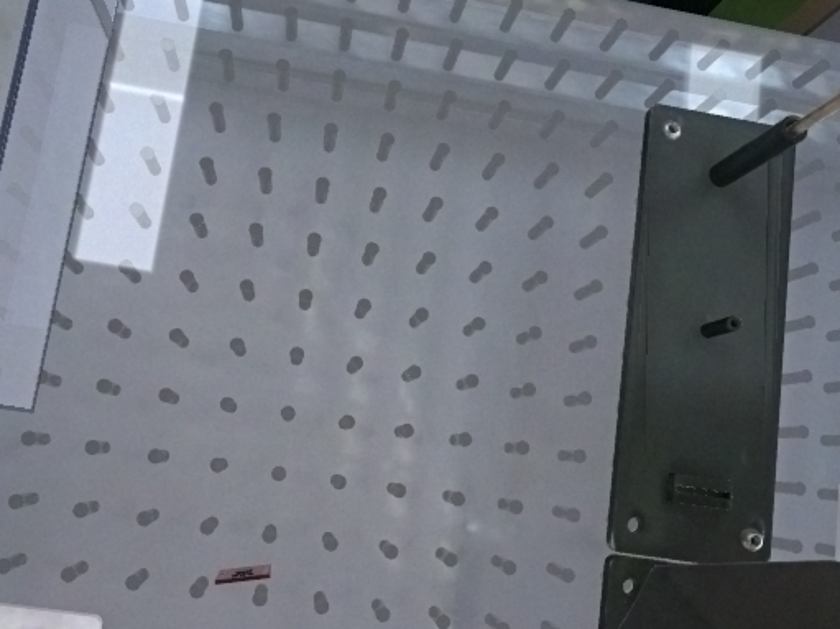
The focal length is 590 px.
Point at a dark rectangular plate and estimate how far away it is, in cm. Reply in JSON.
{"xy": [679, 411], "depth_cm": 25.3}
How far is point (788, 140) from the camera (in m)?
0.23
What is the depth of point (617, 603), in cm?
24.3
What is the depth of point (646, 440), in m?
0.25
